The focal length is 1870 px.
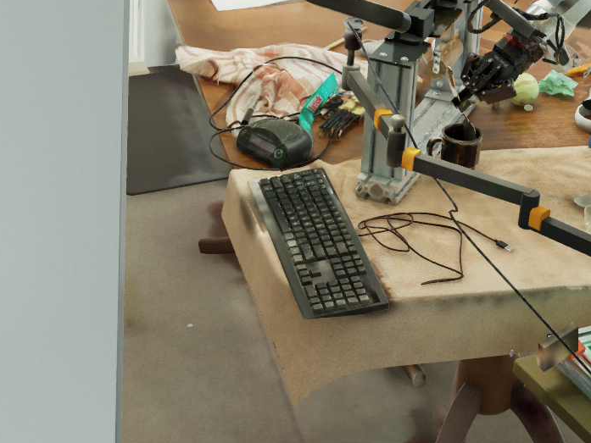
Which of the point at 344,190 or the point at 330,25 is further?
the point at 330,25

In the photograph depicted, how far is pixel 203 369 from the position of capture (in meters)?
4.195

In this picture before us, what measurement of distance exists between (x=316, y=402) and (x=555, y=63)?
1146mm

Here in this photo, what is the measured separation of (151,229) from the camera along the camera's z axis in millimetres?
4722

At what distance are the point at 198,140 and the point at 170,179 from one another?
9.62 inches

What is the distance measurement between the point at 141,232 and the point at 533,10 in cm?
164.2

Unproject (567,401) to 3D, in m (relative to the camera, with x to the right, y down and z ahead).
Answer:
(0.426, 0.282, 2.916)

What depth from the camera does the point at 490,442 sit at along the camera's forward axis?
402.1cm

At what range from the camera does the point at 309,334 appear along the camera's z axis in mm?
3089

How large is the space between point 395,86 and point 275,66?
1.507 ft

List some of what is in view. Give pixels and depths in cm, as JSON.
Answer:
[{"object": "usb cable", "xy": [398, 235], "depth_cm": 323.3}, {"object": "black keyboard", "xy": [287, 208], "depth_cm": 328.1}, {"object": "black clock radio", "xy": [277, 146], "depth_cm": 345.1}, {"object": "green crumpled sheet", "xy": [553, 78], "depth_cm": 378.2}]

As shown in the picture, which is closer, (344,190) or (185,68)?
(344,190)

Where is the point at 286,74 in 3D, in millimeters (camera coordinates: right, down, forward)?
(-18, -288, 3643)

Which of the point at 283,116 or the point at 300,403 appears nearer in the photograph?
the point at 283,116

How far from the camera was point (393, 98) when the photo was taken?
3273 millimetres

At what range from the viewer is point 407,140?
3313 mm

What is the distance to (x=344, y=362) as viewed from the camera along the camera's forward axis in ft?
10.135

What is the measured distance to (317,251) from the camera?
3158mm
